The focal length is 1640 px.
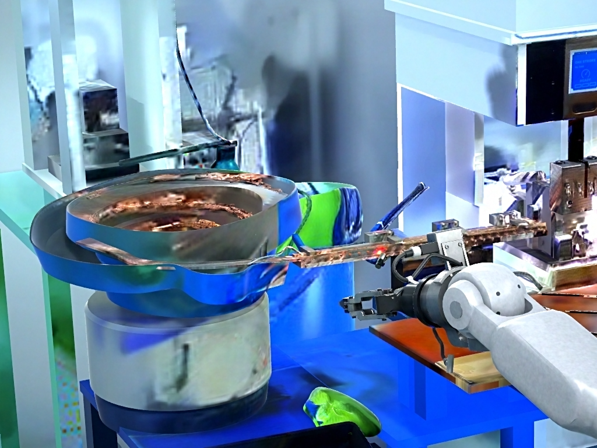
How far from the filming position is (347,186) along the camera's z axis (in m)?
3.279

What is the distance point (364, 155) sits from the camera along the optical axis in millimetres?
3683

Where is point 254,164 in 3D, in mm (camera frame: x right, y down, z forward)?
(-96, -130, 3575)

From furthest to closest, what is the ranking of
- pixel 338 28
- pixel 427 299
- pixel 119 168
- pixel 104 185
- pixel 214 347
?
1. pixel 338 28
2. pixel 119 168
3. pixel 104 185
4. pixel 214 347
5. pixel 427 299

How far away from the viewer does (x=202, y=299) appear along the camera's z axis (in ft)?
8.429

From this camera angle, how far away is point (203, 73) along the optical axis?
11.392 feet

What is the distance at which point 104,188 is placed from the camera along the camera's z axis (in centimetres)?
289.9

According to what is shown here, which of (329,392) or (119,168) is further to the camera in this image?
(119,168)

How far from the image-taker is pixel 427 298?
2.060 meters

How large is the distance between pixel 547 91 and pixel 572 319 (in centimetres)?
81.3

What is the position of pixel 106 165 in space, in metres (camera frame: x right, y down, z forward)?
(-0.387, -0.117, 3.311)

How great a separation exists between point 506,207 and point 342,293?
1.418 feet

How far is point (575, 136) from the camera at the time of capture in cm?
274.4

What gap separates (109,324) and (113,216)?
0.240m

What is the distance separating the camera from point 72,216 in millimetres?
2711

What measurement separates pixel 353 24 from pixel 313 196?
0.641 m

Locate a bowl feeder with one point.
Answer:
(199, 345)

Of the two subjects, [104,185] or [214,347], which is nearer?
[214,347]
